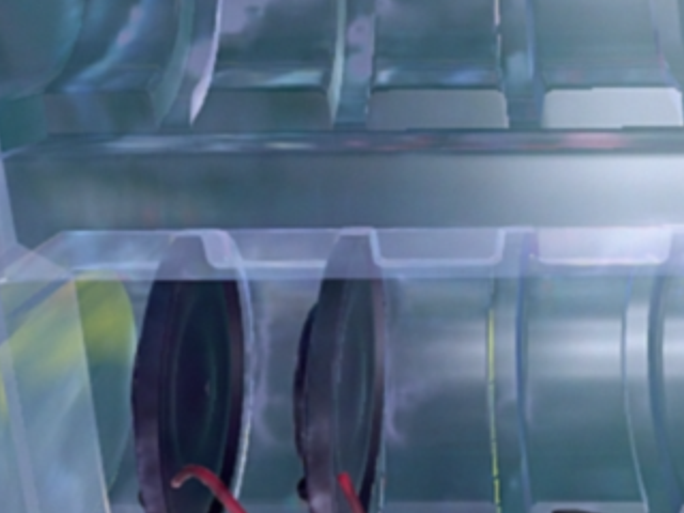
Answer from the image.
Is the black round speaker located at (187, 422) less than 5 cm out from the lens?
a. Yes
b. No
b
Report the depth value at the spot at (204, 328).
a. 1.4 cm
b. 12.0 cm
c. 5.8 cm
d. 2.8 cm
b
Give the depth of the spot at (360, 407) relative to the camera.
a. 11.5 cm
b. 18.3 cm
a
I'm wondering how far the spot at (360, 407) is from the black round speaker located at (187, 422).
a. 3.5 cm
b. 5.8 cm
c. 2.1 cm
c
What's the range from the camera to the spot at (165, 456)?
a. 5.8 cm
b. 3.4 cm
c. 2.0 cm
d. 10.0 cm
d
what is distance of the spot at (368, 509) to the camera
a. 39.1 cm
b. 21.9 cm
c. 6.9 cm
d. 12.3 cm
d
